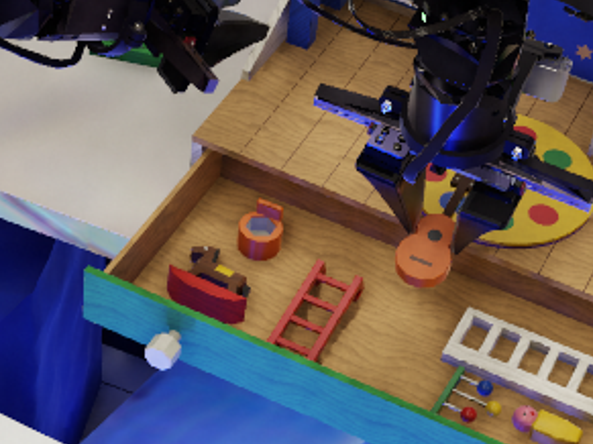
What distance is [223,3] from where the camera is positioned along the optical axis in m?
1.05

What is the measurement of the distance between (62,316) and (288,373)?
2.353 ft

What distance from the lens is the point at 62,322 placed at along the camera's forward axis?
167.4cm

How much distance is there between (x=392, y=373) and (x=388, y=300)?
6.2cm

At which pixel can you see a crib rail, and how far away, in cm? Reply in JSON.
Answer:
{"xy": [561, 396], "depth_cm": 101.6}

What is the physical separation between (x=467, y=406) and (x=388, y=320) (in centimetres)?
8.1

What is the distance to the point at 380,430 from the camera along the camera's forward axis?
98.2 centimetres

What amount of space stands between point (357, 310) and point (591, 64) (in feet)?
0.86

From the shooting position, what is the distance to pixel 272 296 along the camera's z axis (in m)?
1.07

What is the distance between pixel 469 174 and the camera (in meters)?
0.94

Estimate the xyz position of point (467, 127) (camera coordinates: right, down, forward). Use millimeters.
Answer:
(92, -51, 904)

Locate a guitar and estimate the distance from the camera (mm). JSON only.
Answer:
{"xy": [435, 235], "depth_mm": 1014}

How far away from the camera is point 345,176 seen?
1090mm

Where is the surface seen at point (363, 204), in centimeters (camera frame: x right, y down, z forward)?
(4.3, -1.1, 107.3)

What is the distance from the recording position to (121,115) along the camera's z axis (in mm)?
1195

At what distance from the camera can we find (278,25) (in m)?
1.16
